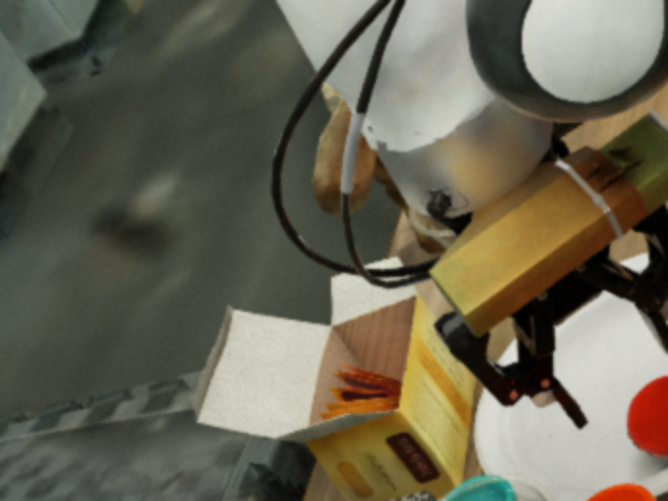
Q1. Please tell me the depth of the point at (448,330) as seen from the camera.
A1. roughly 0.987 m

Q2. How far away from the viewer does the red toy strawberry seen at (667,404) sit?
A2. roughly 1.045 m

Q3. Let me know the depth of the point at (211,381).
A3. roughly 1.170 m

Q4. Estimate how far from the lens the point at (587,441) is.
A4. roughly 1.123 m

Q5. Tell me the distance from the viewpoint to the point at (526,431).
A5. roughly 1.156 m

